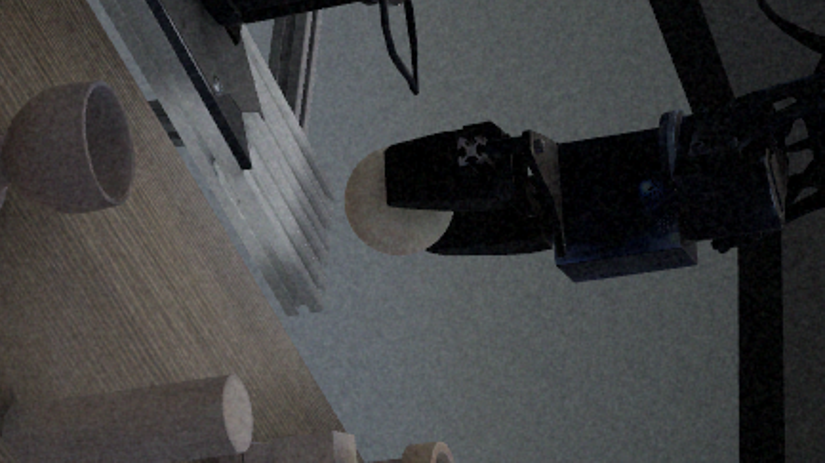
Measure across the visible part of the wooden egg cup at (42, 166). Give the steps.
Real size ≈ 4.3 cm
Opposite edges: (29, 99), (51, 211)
Apparent size = √((51 − 29)² + (211 − 99)²) = 114 px
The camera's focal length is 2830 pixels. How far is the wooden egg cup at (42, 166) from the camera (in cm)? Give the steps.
Depth = focal length × real size ÷ apparent size = 2830 × 4.3 ÷ 114 = 106.7 cm
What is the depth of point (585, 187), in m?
1.045
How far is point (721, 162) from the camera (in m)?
1.010
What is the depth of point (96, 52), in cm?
121.8
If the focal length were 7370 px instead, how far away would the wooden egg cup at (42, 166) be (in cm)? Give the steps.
Depth = focal length × real size ÷ apparent size = 7370 × 4.3 ÷ 114 = 278.0 cm
